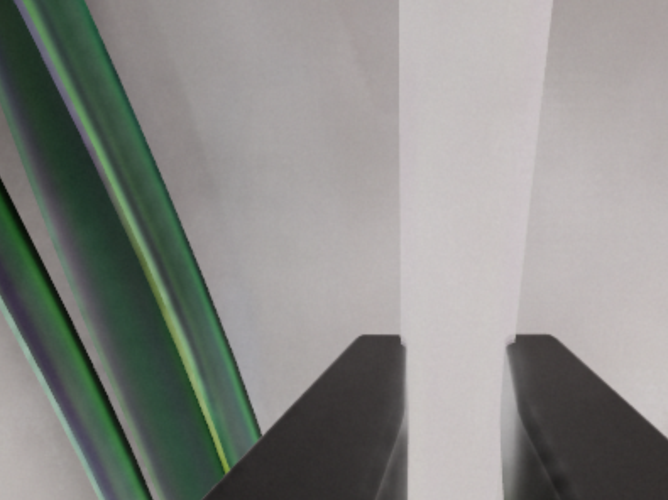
**Question:** Between the spot at <110, 367> and the spot at <396, 340>, what's closest to the camera?
**Answer:** the spot at <396, 340>

**Question:** Between the spot at <195, 311> and the spot at <320, 470>, what's closest to the camera?
**Answer:** the spot at <320, 470>

**Question:** Along the viewing direction, how far away is the spot at <73, 428>, in cm? Spell it out.
**Answer:** thirteen centimetres

**Question:** Find the real distance, not the image one, between the spot at <396, 340> and the spot at <208, 397>. [cm] Spell it out.
**Answer:** three centimetres

**Question:** How far into the scene is the spot at <208, 397>, counting from the camera, in cm? Spell it out.
**Answer:** thirteen centimetres

